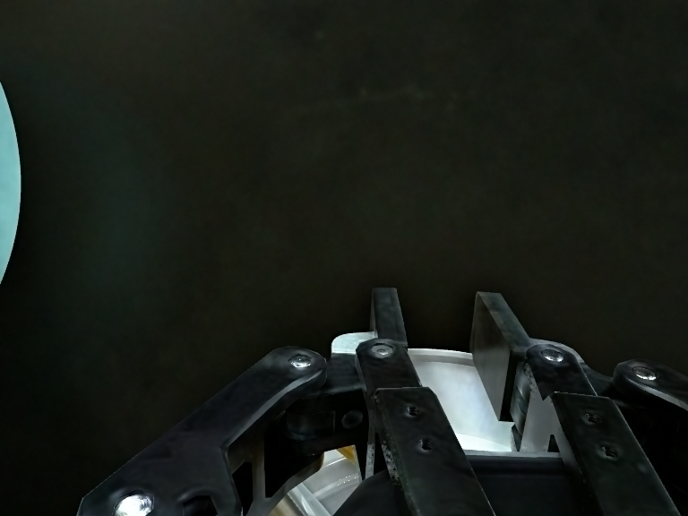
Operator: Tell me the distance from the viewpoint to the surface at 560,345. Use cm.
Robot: 14.2
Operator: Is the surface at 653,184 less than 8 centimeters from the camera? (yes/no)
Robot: no
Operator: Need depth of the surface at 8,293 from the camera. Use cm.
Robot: 17.5
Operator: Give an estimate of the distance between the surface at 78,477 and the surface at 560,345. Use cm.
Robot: 14.9
